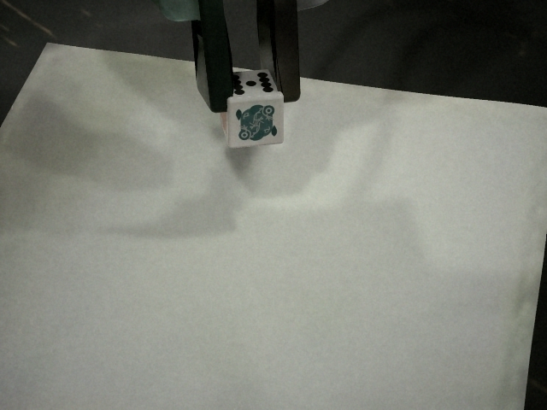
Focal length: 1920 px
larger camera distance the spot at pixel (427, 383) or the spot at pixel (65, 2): spot at pixel (65, 2)
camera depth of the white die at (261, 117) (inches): 20.6
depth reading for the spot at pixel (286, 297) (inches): 20.5
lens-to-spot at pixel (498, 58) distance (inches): 24.2
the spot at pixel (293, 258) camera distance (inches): 21.0
